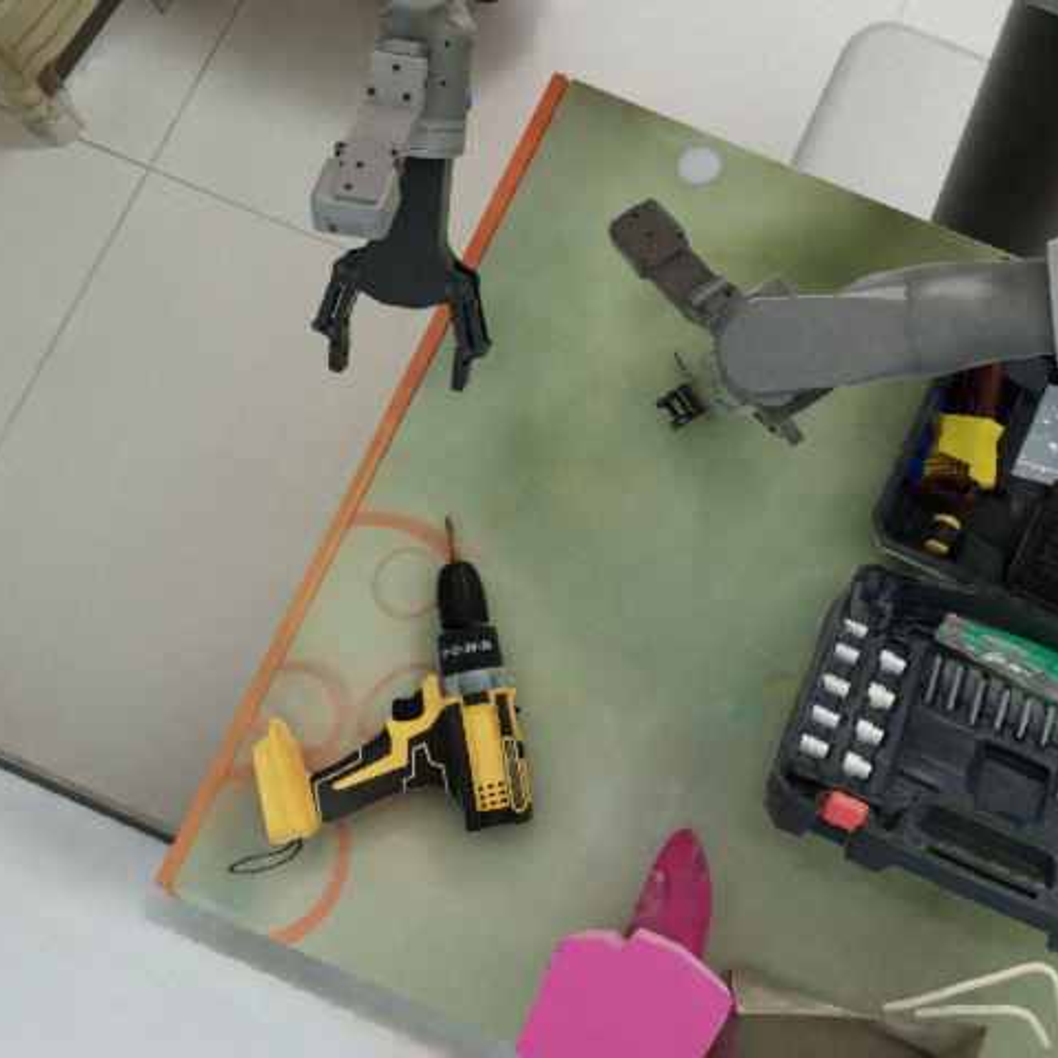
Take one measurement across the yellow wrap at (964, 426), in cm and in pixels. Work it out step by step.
Physical span ≈ 5.4 cm
Endpoints: (932, 417), (1000, 438)
Span in the image = sqrt((1000 - 932)^2 + (438 - 417)^2) = 71 px
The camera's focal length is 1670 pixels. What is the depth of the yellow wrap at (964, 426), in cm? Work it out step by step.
Distance = focal length * physical span / span in the image = 1670 * 5.4 / 71 = 127.0 cm
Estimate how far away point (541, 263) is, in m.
1.321
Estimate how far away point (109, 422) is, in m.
2.065
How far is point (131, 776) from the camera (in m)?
1.971
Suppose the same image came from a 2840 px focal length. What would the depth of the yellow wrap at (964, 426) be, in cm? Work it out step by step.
Distance = focal length * physical span / span in the image = 2840 * 5.4 / 71 = 216.0 cm
